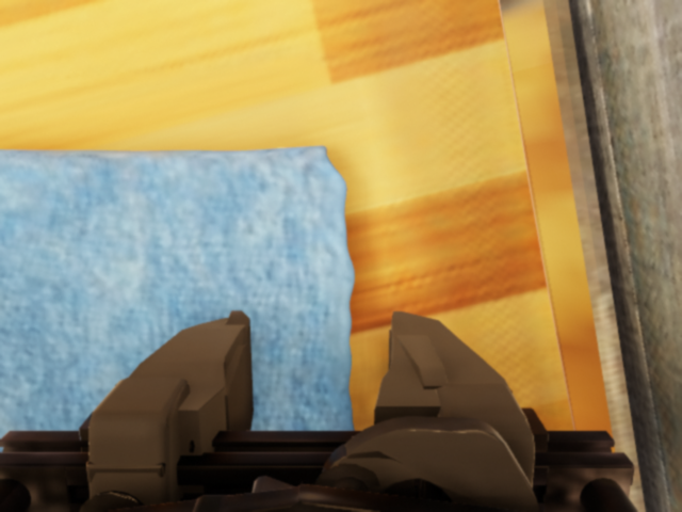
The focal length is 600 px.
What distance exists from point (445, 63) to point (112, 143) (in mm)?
79

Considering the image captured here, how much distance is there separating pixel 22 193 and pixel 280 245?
0.06 metres

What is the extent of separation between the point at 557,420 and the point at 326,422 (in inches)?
2.37

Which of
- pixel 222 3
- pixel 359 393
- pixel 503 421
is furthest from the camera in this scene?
pixel 359 393

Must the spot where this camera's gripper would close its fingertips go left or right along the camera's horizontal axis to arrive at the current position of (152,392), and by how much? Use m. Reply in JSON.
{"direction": "left", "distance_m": 0.025}

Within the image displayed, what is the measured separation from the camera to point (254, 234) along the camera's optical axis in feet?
0.45

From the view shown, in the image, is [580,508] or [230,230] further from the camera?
[230,230]

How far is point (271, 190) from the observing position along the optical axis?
0.14m

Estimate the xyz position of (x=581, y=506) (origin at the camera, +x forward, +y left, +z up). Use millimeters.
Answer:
(90, -36, -38)

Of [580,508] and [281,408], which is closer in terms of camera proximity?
[580,508]

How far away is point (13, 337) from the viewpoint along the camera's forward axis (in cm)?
14.0

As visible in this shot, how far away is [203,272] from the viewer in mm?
139

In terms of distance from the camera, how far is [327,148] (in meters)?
0.14

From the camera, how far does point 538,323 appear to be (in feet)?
0.49

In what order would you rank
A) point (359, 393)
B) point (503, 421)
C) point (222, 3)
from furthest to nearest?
point (359, 393), point (222, 3), point (503, 421)

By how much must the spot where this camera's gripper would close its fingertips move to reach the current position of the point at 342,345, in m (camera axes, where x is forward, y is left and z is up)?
(0.007, -0.005, 0.004)

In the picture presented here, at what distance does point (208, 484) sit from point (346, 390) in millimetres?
60

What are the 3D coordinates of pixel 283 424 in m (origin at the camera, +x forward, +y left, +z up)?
(0.148, 0.014, -0.042)

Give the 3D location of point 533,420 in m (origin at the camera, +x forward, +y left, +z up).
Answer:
(0.096, -0.031, -0.027)

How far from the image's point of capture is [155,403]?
88 millimetres

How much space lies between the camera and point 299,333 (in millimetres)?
142

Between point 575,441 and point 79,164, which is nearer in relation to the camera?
point 575,441

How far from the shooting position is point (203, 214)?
136mm

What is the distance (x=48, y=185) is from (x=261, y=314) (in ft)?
0.18

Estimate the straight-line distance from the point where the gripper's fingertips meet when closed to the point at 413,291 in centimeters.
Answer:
3.0

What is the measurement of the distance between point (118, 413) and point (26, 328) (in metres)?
0.07
